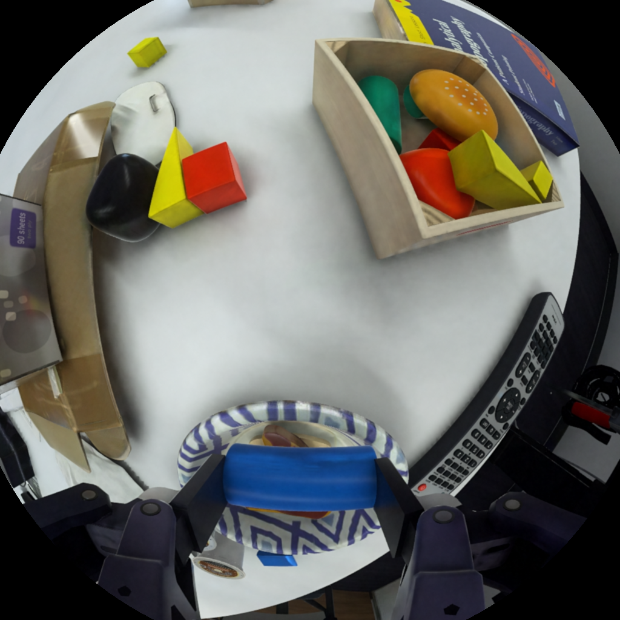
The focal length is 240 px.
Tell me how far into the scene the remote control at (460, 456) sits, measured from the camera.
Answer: 130 mm
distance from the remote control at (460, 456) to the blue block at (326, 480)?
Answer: 130 mm
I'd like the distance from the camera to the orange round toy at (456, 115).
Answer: 89 mm
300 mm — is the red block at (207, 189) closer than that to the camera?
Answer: Yes
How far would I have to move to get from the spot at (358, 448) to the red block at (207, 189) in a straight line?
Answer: 143 mm
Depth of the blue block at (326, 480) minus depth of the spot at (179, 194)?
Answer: -35 mm
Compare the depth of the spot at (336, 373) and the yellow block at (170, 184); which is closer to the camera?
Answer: The yellow block at (170, 184)
